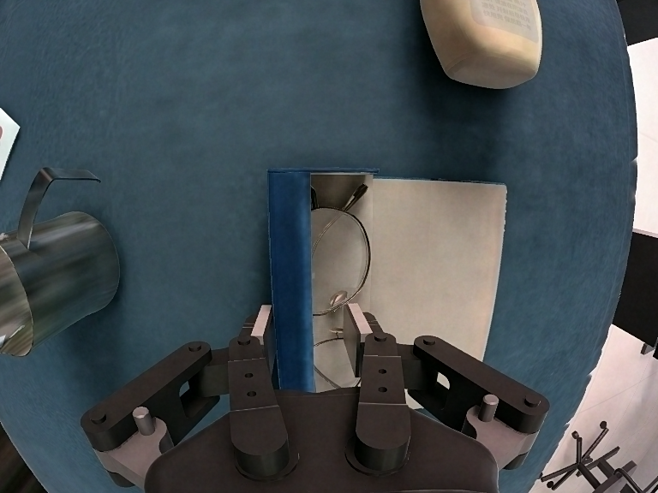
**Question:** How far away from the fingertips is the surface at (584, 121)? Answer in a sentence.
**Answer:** Measured from the fingertips, the surface at (584, 121) is 241 mm away.

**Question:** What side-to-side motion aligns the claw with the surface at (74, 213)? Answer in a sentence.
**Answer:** The side-to-side move that centers the gripper on the surface at (74, 213) is 145 mm left.

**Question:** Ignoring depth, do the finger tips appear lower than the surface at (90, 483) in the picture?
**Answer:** No.

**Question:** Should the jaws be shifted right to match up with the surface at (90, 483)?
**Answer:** No

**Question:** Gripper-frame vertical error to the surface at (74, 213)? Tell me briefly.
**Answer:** The gripper should go 61 mm up.

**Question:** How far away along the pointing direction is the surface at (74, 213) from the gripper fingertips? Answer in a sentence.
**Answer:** The surface at (74, 213) lies ahead of the gripper tips, along the gripper axis, by 13 mm.

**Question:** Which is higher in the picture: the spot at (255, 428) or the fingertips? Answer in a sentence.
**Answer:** The fingertips are higher in the picture.

